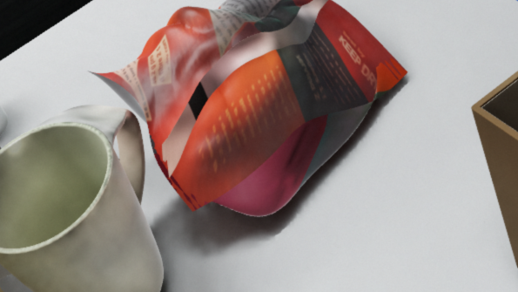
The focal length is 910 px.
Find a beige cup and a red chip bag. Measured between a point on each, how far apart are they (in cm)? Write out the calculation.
Beige cup: pixel (86, 216), depth: about 43.1 cm
Red chip bag: pixel (250, 69), depth: about 51.6 cm
Difference across the image: about 11.0 cm
Depth difference = 51.6 - 43.1 = 8.5 cm
Distance = sqrt(difference across the image^2 + depth difference^2) = sqrt(11.0^2 + 8.5^2) = 13.9 cm
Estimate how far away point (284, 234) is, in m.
0.507
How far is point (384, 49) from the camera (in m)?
0.556
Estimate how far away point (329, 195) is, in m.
0.514
